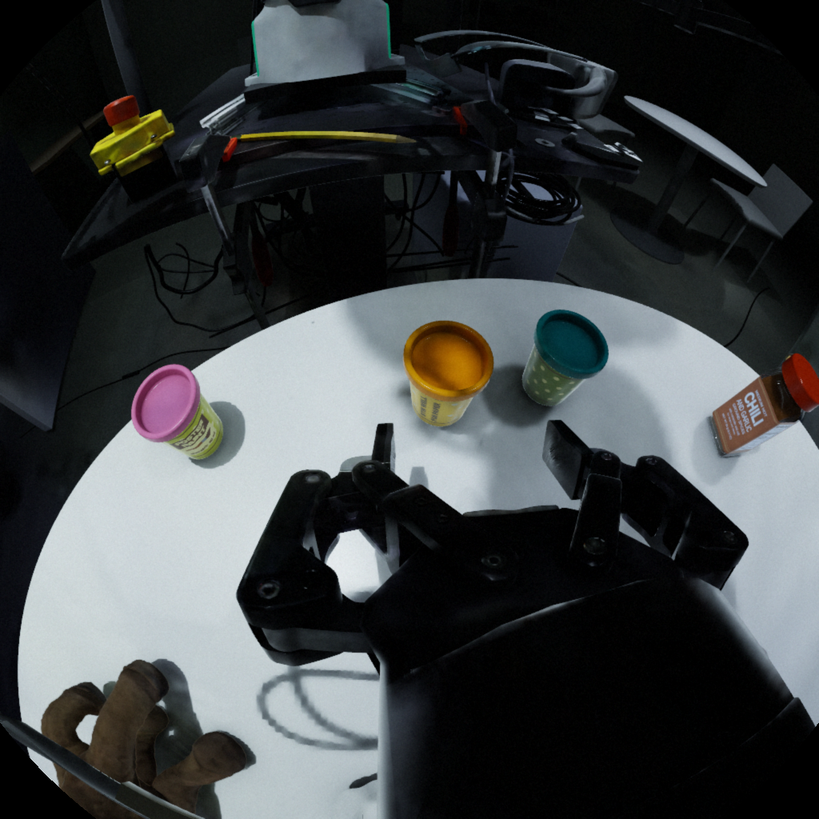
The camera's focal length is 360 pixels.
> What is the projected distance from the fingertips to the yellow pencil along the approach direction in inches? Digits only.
5.0
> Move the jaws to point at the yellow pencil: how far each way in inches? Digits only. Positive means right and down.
(-2.3, -7.5)
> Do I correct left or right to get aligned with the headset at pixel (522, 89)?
right
